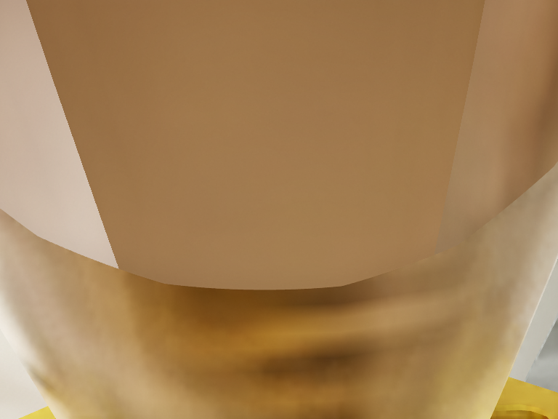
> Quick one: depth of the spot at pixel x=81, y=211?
~1.5 inches
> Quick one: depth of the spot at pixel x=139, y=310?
~0.7 inches
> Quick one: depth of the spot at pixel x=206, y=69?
~1.3 inches
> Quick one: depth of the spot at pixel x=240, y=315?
~0.7 inches
